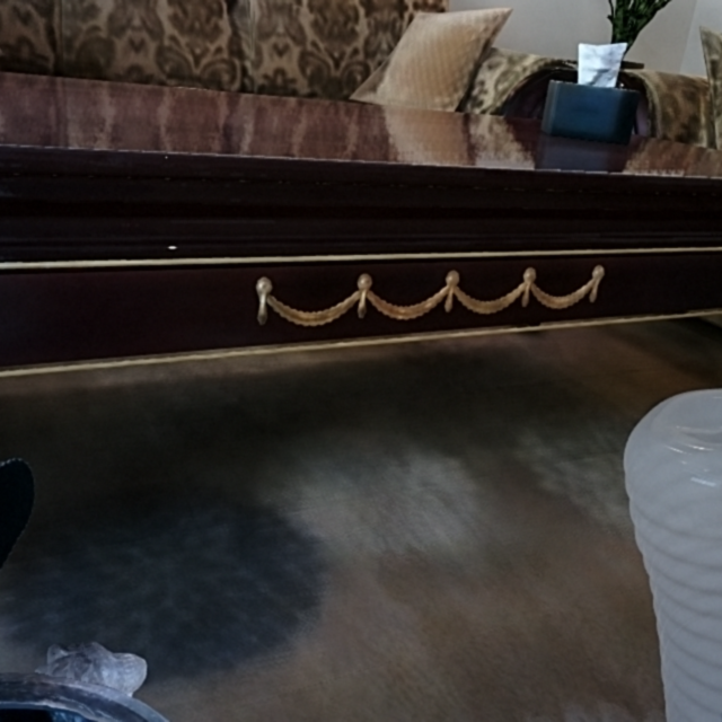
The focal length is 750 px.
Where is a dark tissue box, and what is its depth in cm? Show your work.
Pixel: (599, 122)
Edge pixels: (545, 107), (634, 118)
Apparent size = √((634 - 545)² + (118 - 107)²) = 90 px
Real size ≈ 16.6 cm
Distance = focal length · real size / apparent size = 750 · 16.6 / 90 = 138.3 cm
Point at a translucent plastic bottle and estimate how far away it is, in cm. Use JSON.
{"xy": [707, 494], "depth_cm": 19.5}
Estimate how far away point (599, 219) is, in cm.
93.3
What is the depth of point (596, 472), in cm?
127.0
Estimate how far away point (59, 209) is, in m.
0.623
